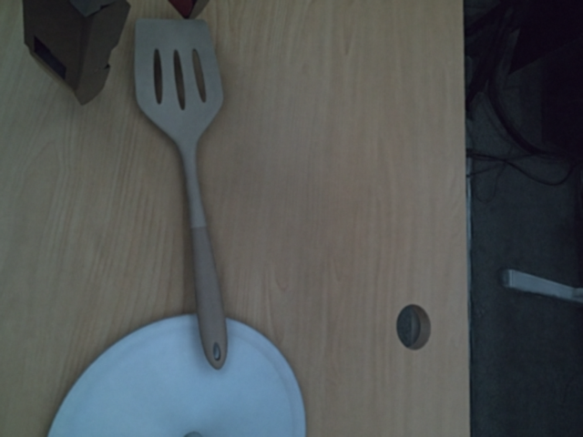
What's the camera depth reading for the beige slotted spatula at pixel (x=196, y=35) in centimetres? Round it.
36 cm.
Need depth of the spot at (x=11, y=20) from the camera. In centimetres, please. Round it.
33 cm.
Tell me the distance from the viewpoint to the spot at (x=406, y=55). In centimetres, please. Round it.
52 cm.
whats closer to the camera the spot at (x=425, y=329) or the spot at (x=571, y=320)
The spot at (x=425, y=329).
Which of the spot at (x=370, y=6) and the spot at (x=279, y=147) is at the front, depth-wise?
The spot at (x=279, y=147).
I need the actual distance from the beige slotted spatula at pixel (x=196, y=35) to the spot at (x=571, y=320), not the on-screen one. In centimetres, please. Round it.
175 cm.
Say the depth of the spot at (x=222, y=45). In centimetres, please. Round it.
41 cm.
